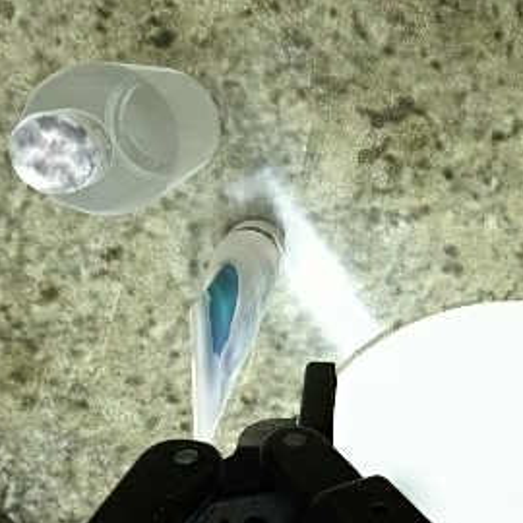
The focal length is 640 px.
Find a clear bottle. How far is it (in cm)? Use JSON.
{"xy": [148, 126], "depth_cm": 24.9}
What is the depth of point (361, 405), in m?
0.581
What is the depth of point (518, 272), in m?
0.403
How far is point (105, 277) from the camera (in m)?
0.395
